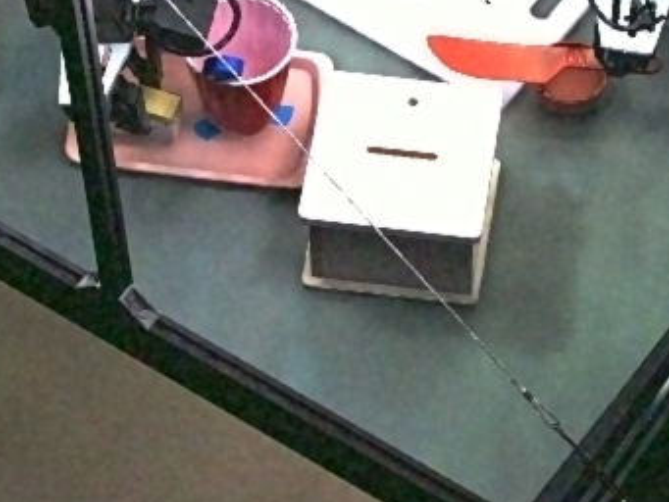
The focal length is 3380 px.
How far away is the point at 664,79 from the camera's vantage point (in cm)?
297.0

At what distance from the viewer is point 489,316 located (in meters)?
2.84

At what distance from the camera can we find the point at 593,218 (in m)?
2.89

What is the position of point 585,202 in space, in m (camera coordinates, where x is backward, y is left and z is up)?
(-2.903, -0.215, 0.041)

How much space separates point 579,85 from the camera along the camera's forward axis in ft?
9.72

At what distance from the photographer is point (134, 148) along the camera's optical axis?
2.95 meters

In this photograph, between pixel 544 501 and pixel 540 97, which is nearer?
pixel 544 501

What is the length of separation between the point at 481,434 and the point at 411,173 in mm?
222

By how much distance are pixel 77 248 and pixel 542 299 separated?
15.73 inches

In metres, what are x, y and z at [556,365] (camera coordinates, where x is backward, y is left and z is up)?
(-2.817, -0.184, -0.095)

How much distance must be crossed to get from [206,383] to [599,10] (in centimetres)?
44.9

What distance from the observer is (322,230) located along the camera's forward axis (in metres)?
2.79

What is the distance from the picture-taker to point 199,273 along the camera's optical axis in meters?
2.88

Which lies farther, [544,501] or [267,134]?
[267,134]

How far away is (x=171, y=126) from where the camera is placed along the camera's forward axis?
2927 mm

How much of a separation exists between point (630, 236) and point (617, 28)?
0.21 metres
